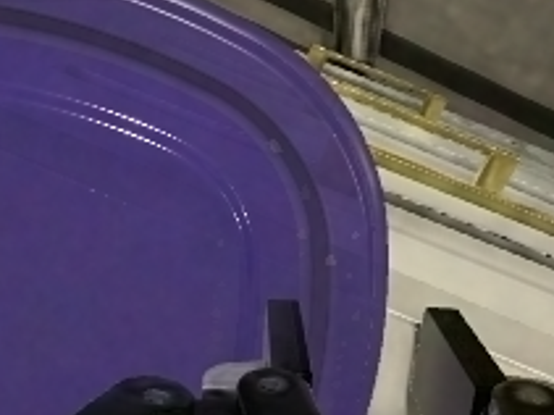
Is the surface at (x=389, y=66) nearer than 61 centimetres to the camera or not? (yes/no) No.
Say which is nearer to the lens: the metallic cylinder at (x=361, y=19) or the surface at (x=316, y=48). The surface at (x=316, y=48).
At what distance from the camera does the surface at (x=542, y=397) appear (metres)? Approx. 0.125 metres.
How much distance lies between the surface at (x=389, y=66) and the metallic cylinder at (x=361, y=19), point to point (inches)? Approx. 3.9 inches.
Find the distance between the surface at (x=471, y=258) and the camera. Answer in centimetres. Approx. 29.7 centimetres.
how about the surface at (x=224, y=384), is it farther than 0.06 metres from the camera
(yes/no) Yes.
